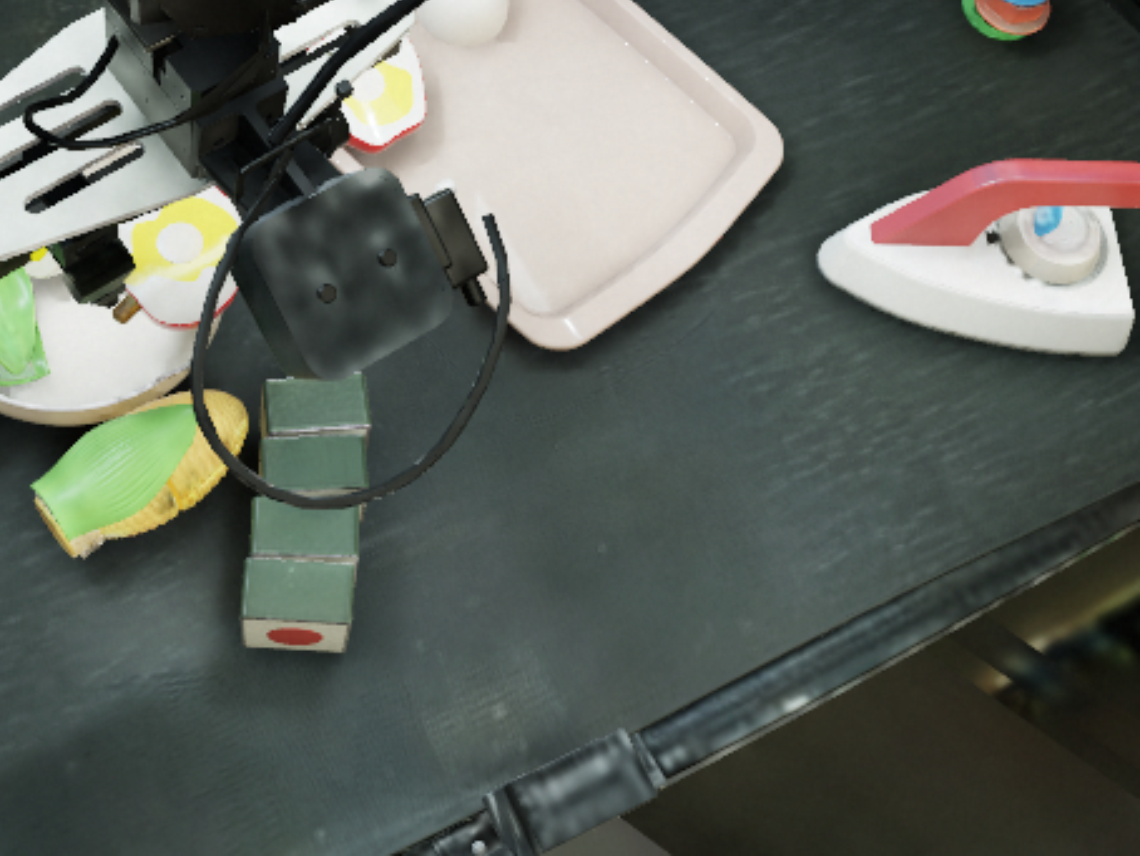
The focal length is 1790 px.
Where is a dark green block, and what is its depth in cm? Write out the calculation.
Location: (279, 606)
Endpoints: (241, 601), (351, 608)
Size in pixels = sqrt((351 - 241)**2 + (608 - 601)**2) = 110 px
True size ~ 3.7 cm
Distance = focal length * true size / size in pixels = 1790 * 3.7 / 110 = 60.2 cm
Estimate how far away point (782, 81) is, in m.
0.77
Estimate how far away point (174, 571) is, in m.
0.64
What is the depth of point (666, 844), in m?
1.34
